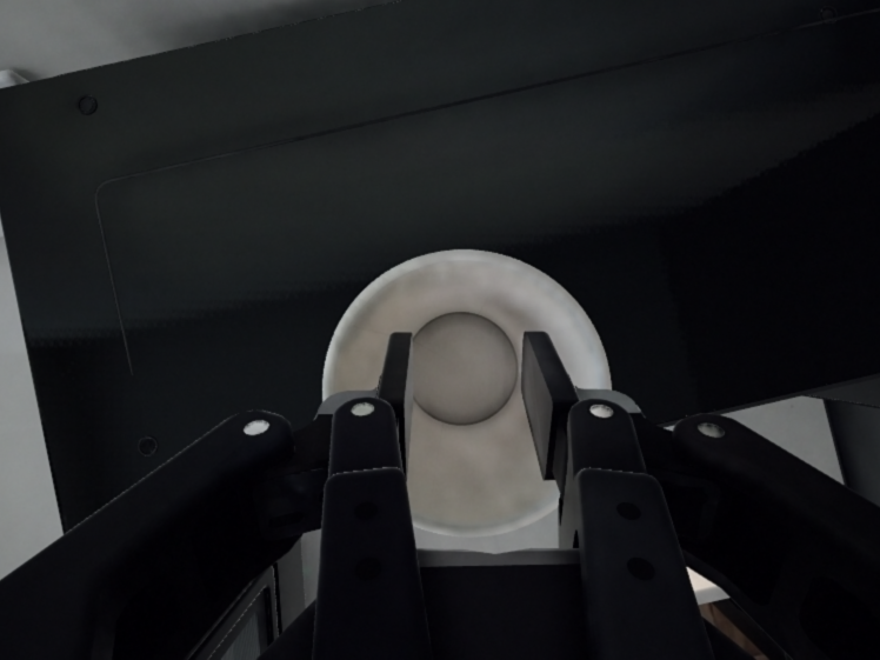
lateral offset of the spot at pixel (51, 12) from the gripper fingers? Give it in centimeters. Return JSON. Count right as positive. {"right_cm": -25.6}
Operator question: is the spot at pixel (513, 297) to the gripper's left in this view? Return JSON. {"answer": false}
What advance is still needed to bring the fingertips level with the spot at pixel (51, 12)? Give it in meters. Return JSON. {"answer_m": 0.235}
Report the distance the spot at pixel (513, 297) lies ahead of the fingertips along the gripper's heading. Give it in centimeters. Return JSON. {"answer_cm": 4.8}
